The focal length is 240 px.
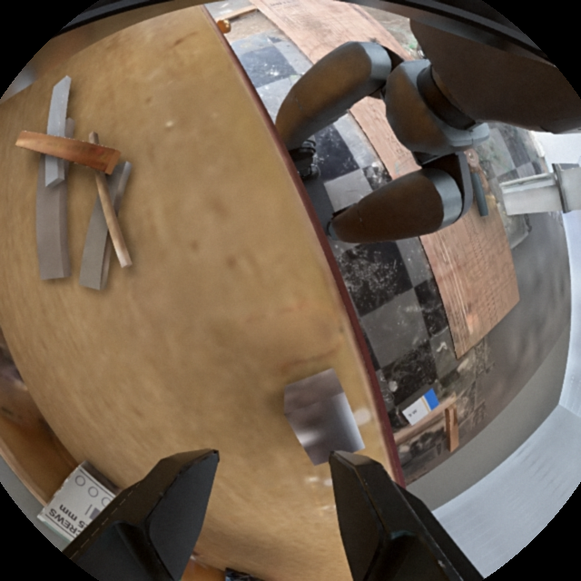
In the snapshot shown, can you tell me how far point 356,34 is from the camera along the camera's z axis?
28.66 inches

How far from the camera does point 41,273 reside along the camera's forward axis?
0.123m

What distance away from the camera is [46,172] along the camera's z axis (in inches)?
4.05

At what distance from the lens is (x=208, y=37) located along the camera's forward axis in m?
0.109

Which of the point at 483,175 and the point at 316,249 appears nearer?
the point at 316,249

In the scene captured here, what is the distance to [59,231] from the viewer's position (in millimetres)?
120

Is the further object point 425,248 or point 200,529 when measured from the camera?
point 425,248

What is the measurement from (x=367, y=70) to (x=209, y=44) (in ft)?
0.740

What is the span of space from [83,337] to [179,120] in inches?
7.22

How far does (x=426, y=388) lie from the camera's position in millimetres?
1047

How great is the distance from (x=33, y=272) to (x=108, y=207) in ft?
0.436

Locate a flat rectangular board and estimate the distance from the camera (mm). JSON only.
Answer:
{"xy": [50, 215], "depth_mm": 117}

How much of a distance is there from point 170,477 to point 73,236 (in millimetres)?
190

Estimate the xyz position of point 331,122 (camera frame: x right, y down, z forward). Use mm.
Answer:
(78, -318, 371)

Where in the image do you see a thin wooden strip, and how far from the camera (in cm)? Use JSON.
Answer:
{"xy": [65, 145], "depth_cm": 9.5}

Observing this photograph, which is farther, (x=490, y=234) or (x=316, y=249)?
(x=490, y=234)

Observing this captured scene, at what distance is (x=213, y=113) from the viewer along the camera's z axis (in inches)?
4.87

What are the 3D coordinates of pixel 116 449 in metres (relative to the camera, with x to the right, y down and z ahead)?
(-0.181, 0.166, 0.163)

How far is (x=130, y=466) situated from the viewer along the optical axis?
0.548 feet
